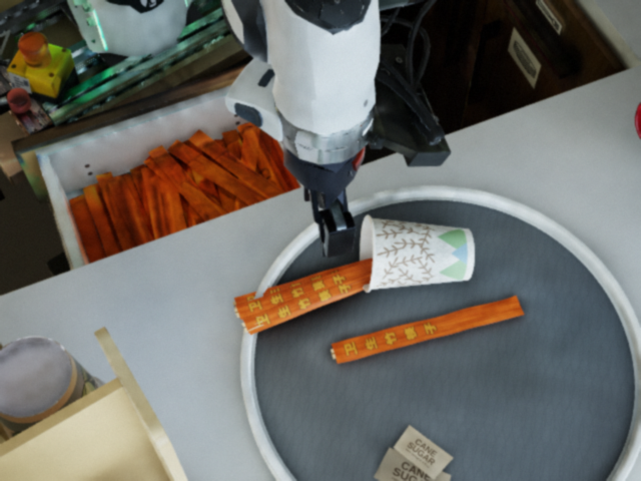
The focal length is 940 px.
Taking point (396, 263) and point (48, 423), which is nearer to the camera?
point (48, 423)

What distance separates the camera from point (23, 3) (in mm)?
1496

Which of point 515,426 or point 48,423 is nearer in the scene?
point 48,423

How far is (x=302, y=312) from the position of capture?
1091 millimetres

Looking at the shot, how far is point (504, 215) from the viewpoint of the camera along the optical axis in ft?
3.82

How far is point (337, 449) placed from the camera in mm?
1020

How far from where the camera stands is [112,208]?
1363 mm

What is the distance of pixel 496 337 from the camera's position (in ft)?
3.56

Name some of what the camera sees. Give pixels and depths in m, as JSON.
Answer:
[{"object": "paper coffee cup", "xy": [412, 253], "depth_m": 1.058}, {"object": "orange stick packet", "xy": [237, 169], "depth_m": 1.372}]

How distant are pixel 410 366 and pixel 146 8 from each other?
0.68m

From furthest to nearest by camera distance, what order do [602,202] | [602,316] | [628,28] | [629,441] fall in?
[628,28], [602,202], [602,316], [629,441]

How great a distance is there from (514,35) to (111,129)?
0.73 m

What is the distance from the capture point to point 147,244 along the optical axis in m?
1.17

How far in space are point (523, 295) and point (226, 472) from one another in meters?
0.40

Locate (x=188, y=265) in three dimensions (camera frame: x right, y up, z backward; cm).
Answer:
(-16.2, -3.0, -115.8)

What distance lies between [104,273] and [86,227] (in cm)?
23.5

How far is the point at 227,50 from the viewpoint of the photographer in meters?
1.51

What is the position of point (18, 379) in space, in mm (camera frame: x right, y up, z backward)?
(-208, -96, -650)
